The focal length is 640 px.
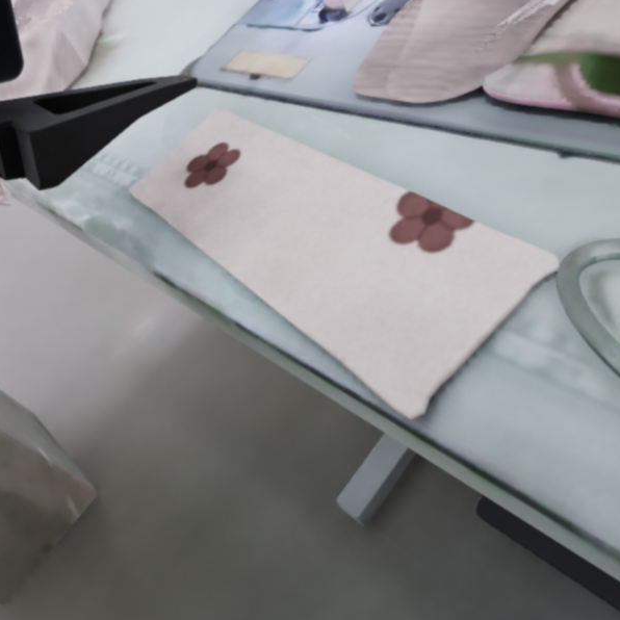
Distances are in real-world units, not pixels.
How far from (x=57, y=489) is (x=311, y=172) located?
106.5cm

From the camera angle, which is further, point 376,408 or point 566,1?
point 566,1

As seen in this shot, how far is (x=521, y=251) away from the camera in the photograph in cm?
20.2

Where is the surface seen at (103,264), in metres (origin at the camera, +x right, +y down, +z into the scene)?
(-0.554, -0.122, 1.656)

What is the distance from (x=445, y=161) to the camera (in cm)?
24.2

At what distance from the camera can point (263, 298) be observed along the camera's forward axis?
0.233 metres

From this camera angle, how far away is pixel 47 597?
113.6cm

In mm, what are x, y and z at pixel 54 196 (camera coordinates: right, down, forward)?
(-150, -67, 356)

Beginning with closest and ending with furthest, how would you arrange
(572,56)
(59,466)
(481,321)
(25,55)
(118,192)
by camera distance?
(481,321)
(572,56)
(118,192)
(25,55)
(59,466)

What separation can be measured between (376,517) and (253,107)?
0.805 metres

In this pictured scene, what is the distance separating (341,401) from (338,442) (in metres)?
0.884

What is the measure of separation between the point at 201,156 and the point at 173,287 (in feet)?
0.236

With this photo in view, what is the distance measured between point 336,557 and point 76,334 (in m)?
0.870

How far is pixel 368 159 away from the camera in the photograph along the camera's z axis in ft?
0.853

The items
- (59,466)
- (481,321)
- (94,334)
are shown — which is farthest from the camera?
(94,334)

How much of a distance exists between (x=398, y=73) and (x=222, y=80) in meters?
0.120

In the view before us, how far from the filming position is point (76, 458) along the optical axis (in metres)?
1.297

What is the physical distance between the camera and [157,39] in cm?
42.5

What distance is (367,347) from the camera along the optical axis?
203 millimetres

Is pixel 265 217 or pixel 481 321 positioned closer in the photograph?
pixel 481 321

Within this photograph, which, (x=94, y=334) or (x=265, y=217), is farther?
(x=94, y=334)

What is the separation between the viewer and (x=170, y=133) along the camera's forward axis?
0.338 metres

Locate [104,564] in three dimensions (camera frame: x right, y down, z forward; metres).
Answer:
(-0.362, 0.442, 1.131)
